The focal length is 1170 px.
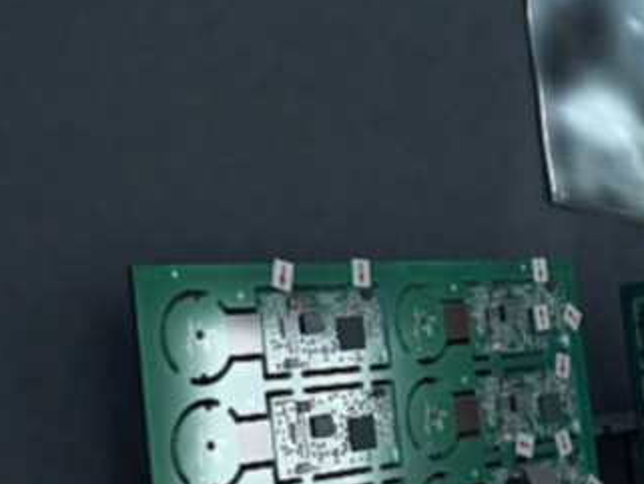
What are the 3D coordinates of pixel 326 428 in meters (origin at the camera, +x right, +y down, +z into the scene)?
(0.001, 0.038, 0.239)

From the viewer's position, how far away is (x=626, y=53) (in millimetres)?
398

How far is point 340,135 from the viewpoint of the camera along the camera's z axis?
12.17 inches

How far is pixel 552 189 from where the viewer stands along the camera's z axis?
36.1cm

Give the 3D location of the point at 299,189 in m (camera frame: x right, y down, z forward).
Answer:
(-0.006, -0.013, 0.296)

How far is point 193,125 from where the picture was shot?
0.908ft

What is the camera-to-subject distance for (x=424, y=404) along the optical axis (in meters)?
0.263

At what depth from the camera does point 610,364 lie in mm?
372

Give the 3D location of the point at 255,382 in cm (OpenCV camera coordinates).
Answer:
(-1.3, 2.8, 23.1)

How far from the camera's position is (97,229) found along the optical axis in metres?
0.253

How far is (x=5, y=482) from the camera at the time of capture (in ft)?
0.749

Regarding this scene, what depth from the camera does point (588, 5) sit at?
1.279 ft
